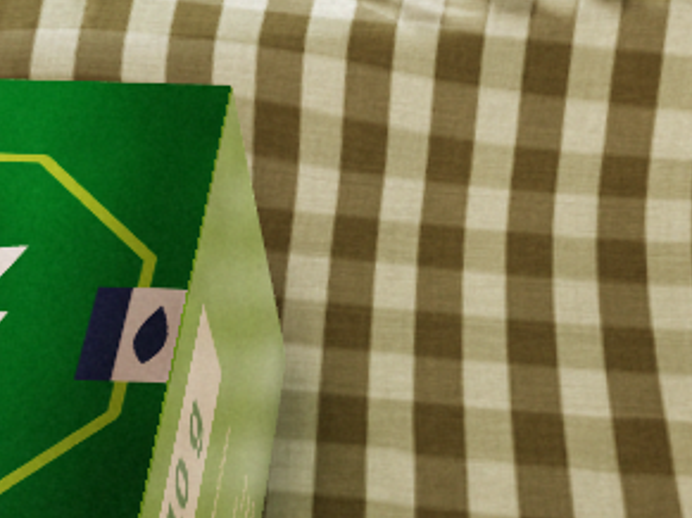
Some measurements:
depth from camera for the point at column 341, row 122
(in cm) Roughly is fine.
31
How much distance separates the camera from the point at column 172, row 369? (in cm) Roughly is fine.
20
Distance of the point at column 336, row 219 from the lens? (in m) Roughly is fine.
0.30
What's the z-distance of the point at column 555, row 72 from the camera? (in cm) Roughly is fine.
31
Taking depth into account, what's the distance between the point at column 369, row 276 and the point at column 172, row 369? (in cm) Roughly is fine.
10
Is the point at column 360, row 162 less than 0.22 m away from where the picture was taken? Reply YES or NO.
NO
